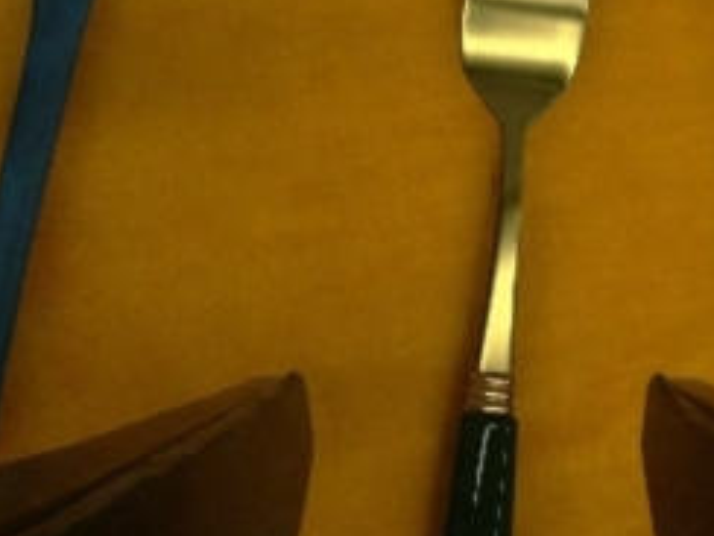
Input: Estimate the camera's range to the surface at x=320, y=467. (Unit: metres) Leave out the unit.
Output: 0.178
Input: Please tell me the depth of the surface at x=188, y=332 as seen from the camera. (Unit: metres) Leave out the unit.
Output: 0.176
Input: What's the z-distance of the surface at x=618, y=493 from the camera? (Unit: metres) Leave out the unit.
Output: 0.184
Input: Any idea how far the surface at x=320, y=467 is from the surface at x=618, y=493? (Unit: metres) Leave out the unit.
Output: 0.054
Input: Which is nearer in depth, the surface at x=153, y=197 or the surface at x=659, y=534?
Output: surface at x=659, y=534
Input: If you stretched a string from the surface at x=332, y=36 straight to the surface at x=153, y=197, how long would it be? (Unit: metres) Leave out the unit.
Output: 0.042
